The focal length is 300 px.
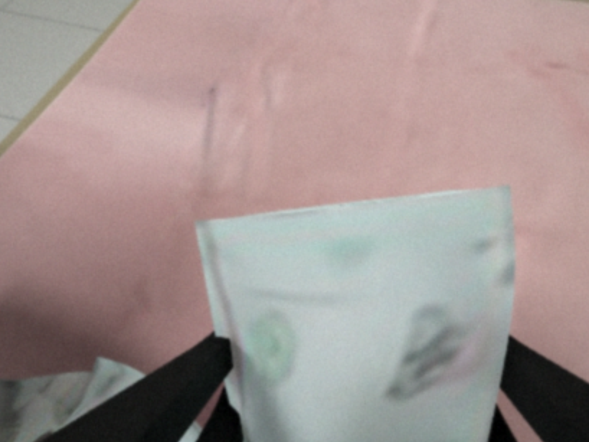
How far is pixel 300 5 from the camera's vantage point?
1.414ft

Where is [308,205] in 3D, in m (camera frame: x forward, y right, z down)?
(0.296, 0.018, -0.015)

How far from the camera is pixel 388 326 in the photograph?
0.06 m

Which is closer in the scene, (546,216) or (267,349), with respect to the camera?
(267,349)

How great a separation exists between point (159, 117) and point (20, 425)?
0.29 metres

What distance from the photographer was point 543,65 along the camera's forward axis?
12.82 inches

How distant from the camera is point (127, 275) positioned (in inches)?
11.67

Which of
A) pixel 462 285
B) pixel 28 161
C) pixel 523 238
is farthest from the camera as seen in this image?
pixel 28 161

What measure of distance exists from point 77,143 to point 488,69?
1.569ft

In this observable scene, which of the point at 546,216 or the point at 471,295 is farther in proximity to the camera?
the point at 546,216

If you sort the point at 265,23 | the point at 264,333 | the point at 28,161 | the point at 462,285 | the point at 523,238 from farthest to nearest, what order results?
1. the point at 265,23
2. the point at 28,161
3. the point at 523,238
4. the point at 264,333
5. the point at 462,285

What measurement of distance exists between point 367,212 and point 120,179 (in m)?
0.34

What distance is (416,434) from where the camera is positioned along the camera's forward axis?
0.208 ft

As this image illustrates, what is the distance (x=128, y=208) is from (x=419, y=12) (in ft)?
1.44

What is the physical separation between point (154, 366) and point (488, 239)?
0.891 ft

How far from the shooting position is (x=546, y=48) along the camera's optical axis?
0.34 metres

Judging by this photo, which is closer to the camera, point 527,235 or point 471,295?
point 471,295

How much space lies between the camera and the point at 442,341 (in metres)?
0.06

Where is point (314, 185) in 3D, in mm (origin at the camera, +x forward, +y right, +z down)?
(305, 24, -36)

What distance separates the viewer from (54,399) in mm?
170

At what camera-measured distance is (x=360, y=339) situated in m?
0.06

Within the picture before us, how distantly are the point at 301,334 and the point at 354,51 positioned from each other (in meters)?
0.40

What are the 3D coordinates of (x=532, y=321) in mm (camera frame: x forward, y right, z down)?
(215, 200, 86)
